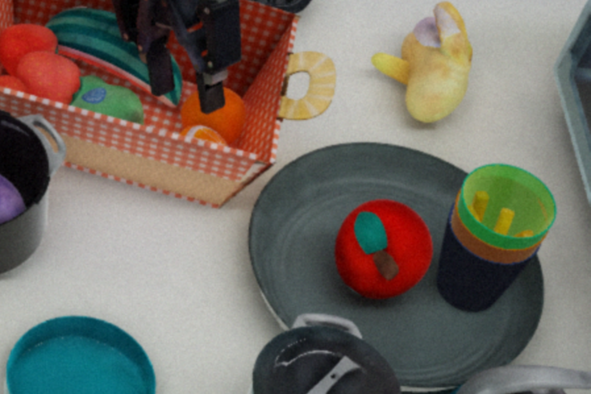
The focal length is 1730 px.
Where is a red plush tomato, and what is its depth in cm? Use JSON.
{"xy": [378, 252], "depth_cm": 138.1}
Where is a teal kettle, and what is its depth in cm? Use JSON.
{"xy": [511, 377], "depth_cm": 125.8}
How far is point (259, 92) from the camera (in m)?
1.489
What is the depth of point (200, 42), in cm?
138.5
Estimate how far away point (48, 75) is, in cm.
143.7
